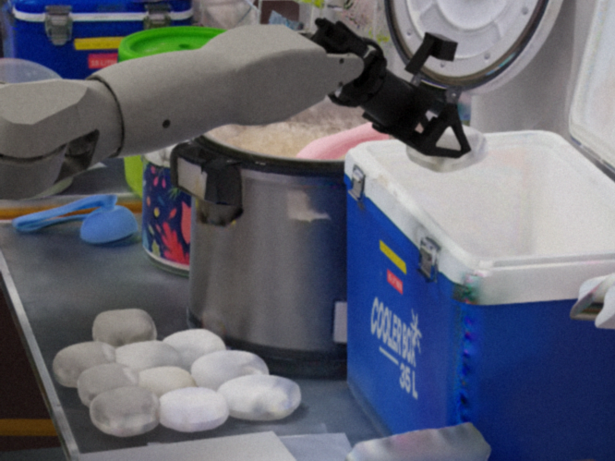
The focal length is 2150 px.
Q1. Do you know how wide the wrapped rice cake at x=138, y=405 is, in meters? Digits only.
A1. 0.09

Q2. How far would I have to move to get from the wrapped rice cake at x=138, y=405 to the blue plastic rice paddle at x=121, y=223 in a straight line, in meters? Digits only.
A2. 0.73

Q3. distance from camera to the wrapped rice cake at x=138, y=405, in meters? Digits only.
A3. 2.82

